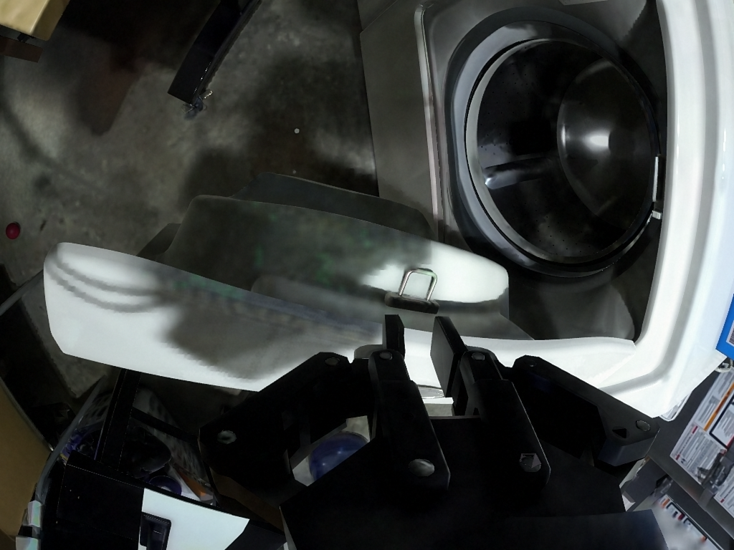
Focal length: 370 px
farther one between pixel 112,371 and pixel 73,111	Pixel 112,371
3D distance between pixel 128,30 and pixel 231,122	44 cm
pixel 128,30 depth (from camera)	72 cm
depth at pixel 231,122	91 cm
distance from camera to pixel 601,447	8 cm
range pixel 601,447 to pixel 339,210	48 cm
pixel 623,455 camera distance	8 cm
